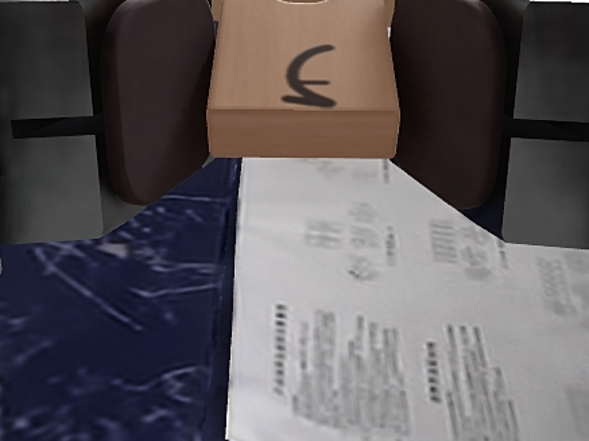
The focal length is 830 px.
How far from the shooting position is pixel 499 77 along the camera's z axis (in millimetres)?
107

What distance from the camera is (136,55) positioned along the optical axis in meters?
0.112

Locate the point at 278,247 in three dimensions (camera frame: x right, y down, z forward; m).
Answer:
(-0.007, 0.011, 0.344)

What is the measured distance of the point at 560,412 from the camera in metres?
0.307

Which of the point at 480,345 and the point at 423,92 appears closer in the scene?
the point at 423,92

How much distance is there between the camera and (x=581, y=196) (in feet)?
0.361

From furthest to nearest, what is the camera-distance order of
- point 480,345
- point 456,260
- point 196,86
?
point 456,260
point 480,345
point 196,86

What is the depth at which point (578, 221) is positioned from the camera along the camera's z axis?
0.111 metres

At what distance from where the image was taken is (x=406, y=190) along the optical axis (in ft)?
1.251

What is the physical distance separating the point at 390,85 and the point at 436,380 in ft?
0.677

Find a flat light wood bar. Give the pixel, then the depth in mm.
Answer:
[260, 92], 122 mm

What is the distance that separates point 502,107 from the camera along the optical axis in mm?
109

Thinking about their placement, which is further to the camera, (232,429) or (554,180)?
(232,429)

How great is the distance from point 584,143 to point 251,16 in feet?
0.193

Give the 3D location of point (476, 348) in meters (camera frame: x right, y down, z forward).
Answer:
(0.070, 0.049, 0.323)

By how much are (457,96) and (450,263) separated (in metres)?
0.244

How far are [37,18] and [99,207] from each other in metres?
0.027

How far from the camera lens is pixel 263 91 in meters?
0.122
